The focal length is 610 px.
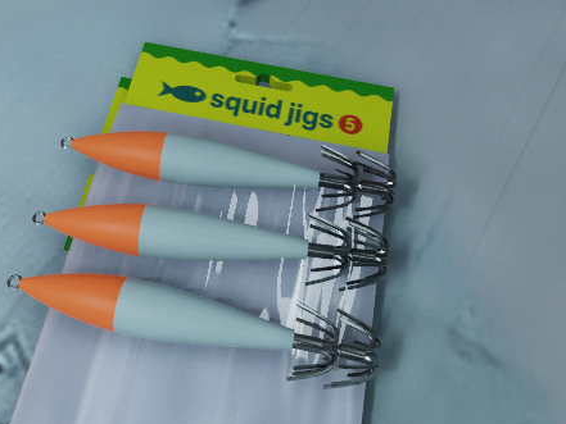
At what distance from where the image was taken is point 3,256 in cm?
19.6

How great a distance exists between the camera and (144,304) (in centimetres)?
17.2

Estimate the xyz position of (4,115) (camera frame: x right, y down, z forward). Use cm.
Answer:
(-10.2, -3.5, 21.7)

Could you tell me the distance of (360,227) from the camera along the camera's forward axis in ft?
0.616

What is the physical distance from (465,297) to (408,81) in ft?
0.284

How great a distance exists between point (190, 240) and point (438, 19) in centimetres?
14.6

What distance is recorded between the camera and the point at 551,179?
0.752 ft

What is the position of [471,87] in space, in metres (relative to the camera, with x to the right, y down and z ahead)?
(0.073, -0.048, 0.243)

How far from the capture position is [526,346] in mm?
203

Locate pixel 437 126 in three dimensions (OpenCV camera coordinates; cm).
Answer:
(5.7, -3.2, 23.4)

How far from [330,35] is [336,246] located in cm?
9.9

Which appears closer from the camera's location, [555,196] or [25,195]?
[25,195]

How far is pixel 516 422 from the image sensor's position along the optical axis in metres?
0.192

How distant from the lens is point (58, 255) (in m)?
0.198

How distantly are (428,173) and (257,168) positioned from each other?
67 millimetres

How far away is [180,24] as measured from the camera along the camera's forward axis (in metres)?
0.242

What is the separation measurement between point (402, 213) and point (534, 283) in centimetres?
4.8

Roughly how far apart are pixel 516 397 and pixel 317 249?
7.8 centimetres

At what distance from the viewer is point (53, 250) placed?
0.199 meters
